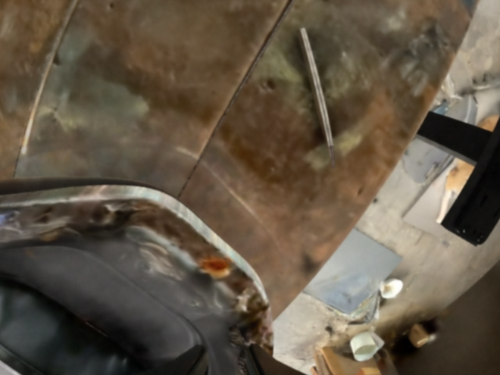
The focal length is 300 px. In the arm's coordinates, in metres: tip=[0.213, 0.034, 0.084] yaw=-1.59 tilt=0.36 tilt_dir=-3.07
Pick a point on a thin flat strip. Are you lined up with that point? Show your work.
Thin flat strip: pixel (320, 97)
Going straight down, the gripper lands at: (227, 283)
Gap right in the picture ≈ 0.072 m
Gap up in the picture ≈ 0.108 m
Picture right, in the arm's axes = (cos(yaw), sin(yaw)) = (cos(-1.59), sin(-1.59)) = (-0.019, -1.000)
Picture up, in the arm's axes = (-sin(yaw), cos(yaw)) = (1.000, -0.019)
Move = gap right × picture right + gap up × picture up = 0.072 × (-0.019, -1.000) + 0.108 × (1.000, -0.019) = (0.107, -0.074) m
New position = tip + move = (0.213, 0.034) + (0.107, -0.074) = (0.320, -0.040) m
Distance to move = √(0.107² + (-0.074)²) = 0.130 m
Lined up (within 0.02 m)? 0.130 ≥ 0.02, so no
